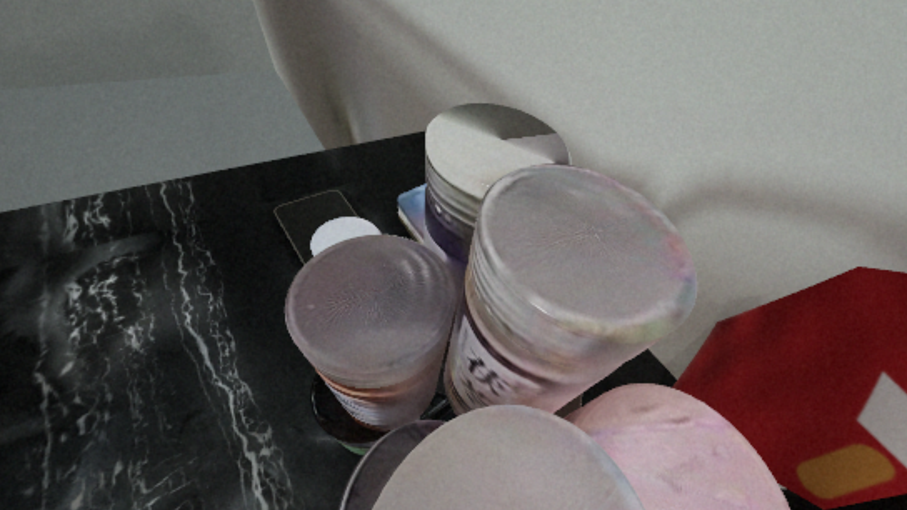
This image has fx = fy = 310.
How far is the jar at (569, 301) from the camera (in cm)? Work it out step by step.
Real size ≈ 6.1 cm
Endpoints: (463, 279), (680, 325)
Size in pixels = √((680 - 463)² + (325 - 279)²) = 222 px
Depth = focal length · real size / size in pixels = 310 · 6.1 / 222 = 8.5 cm
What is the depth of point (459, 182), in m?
0.115
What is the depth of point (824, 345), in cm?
16.7
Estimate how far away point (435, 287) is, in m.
0.124
